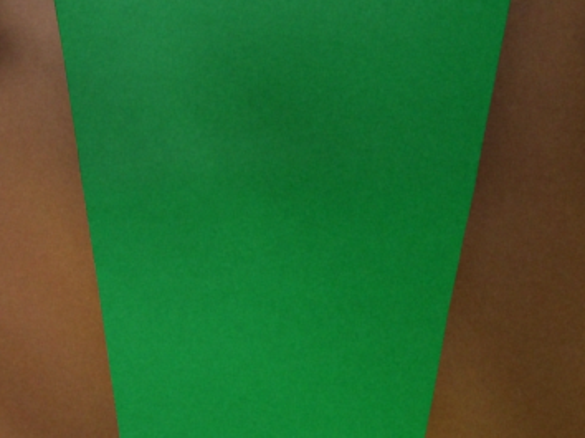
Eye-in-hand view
Query: Estimate how far from the lens the spot at (352,260) is.
Result: Approximately 12.7cm
Query: Where do I need to move, side to side and up and down, to be pointing at the spot at (463,202)?
Result: Right: 2.5cm; down: 1.6cm
Query: Along the approach axis, how far is the spot at (463,202) ahead of the jaws?
Result: Approximately 1.4cm
